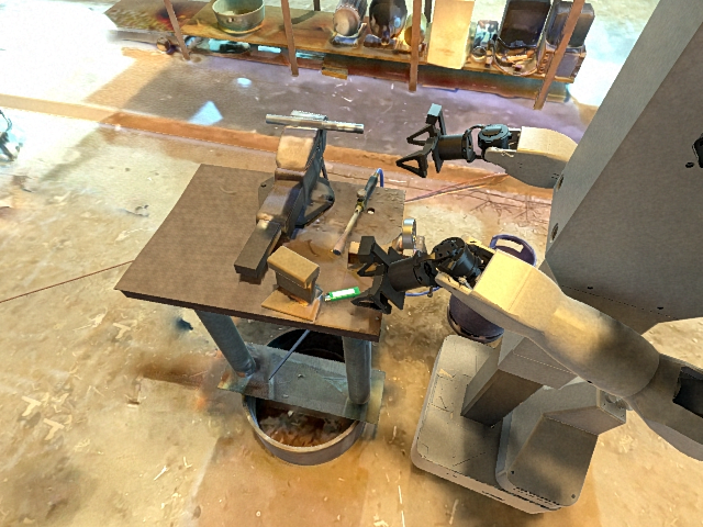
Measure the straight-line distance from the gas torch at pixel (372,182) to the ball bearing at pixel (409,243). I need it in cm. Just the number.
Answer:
36.3
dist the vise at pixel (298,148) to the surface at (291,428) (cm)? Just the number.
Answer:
111.9
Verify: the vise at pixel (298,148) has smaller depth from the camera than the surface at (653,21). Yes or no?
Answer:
no
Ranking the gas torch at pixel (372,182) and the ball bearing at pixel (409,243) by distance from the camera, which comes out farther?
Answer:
gas torch
